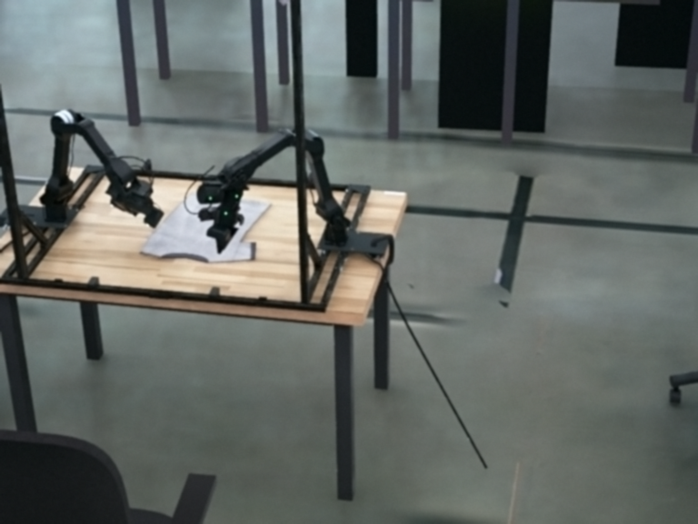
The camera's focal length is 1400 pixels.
From this vantage point, how far off is the chair near (673,397)? Answer in m. 4.86 meters
what is distance of pixel (385,490) to the camera
Answer in m. 4.50 meters
How far does the camera sit from pixel (432,303)? Answer in m. 5.48 meters
Determine whether pixel (437,414) is positioned at a distance of less than 9.3 meters from the camera. yes
Compute the depth of pixel (566,448) in camera coordinates. Answer in m. 4.68 meters
